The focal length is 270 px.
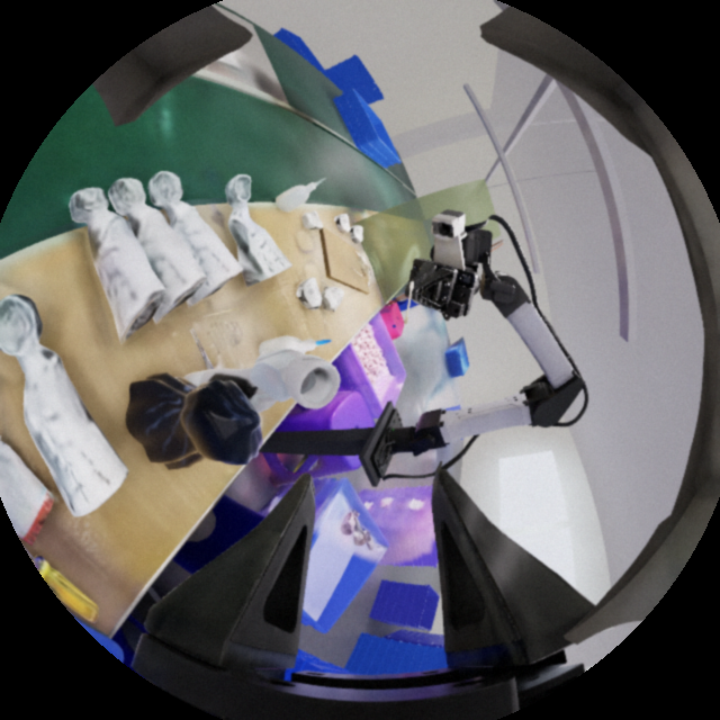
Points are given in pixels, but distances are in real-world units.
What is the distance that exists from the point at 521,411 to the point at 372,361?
3.584ft

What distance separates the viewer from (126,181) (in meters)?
0.152

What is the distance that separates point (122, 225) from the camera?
15.6 centimetres

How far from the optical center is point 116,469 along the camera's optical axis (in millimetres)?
126

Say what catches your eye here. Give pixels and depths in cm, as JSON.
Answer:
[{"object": "brown rectangular board", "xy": [332, 246], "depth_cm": 58.3}]

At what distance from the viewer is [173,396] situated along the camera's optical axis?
0.580 ft

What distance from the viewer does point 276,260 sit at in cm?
35.2

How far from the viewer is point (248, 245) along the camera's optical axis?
0.322m

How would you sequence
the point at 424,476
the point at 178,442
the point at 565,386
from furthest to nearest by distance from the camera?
the point at 424,476, the point at 565,386, the point at 178,442

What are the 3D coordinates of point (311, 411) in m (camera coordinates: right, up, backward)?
(-0.196, -0.205, -1.040)

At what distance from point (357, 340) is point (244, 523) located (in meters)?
1.015

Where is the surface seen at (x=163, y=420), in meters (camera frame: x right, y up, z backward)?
(-0.158, -0.049, -0.170)

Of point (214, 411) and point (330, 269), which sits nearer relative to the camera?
point (214, 411)

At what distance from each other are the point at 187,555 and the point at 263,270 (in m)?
0.721

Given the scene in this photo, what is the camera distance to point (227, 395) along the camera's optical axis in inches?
6.04

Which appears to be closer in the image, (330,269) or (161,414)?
(161,414)

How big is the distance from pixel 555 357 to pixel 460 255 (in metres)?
0.264

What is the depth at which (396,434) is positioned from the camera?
60.0cm
